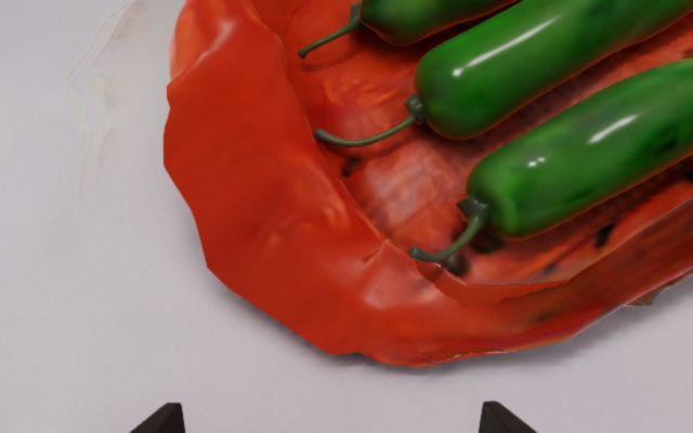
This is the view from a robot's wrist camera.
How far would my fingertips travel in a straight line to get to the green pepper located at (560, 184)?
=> approximately 10.7 cm
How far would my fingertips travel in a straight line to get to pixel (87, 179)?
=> approximately 18.5 cm
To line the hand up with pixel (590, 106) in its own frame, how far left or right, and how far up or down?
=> 8.9 cm to the right and 5.0 cm up
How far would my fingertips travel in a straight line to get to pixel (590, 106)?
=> approximately 13.7 cm
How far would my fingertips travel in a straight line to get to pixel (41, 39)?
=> approximately 26.4 cm
